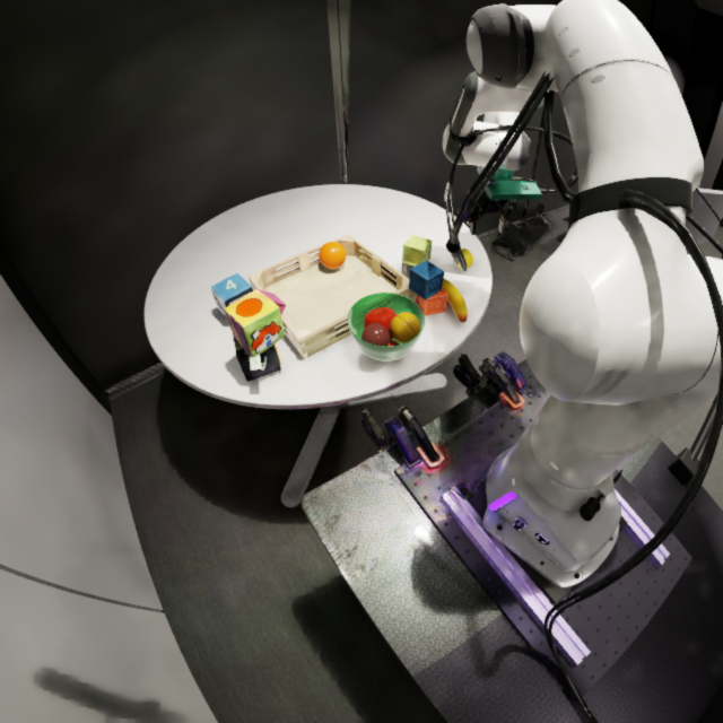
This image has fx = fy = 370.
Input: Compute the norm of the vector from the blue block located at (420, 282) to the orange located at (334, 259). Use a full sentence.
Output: The 3D distance between the blue block located at (420, 282) and the orange located at (334, 259) comes to 0.8 ft.
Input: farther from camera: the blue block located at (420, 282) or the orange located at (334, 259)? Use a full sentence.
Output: Between the blue block located at (420, 282) and the orange located at (334, 259), the greater distance from the camera belongs to the orange.
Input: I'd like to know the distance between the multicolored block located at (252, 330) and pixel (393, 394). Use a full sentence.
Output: The distance separating the multicolored block located at (252, 330) and pixel (393, 394) is roughly 3.3 ft.
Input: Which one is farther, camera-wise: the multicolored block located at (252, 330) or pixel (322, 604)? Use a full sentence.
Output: Looking at the multicolored block located at (252, 330) and pixel (322, 604), the one further back is pixel (322, 604).
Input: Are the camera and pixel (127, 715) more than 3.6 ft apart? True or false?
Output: false
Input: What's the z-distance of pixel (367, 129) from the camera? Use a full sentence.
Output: In camera coordinates, pixel (367, 129) has a depth of 4.7 ft.
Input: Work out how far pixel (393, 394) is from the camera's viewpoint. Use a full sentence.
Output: The camera sees pixel (393, 394) at a depth of 5.2 ft.
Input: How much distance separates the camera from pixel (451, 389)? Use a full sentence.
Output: The image puts pixel (451, 389) at a depth of 5.3 ft.
